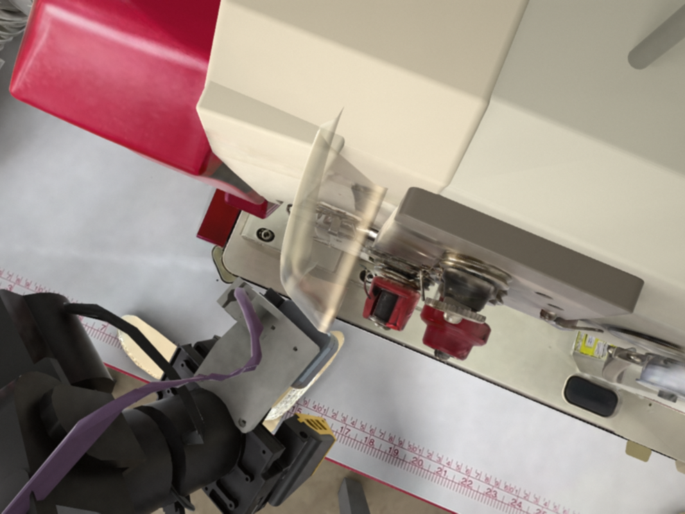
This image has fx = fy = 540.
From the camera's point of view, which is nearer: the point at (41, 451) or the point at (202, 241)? The point at (41, 451)
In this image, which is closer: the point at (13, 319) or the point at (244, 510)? The point at (13, 319)
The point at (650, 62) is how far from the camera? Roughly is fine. Around 0.11 m
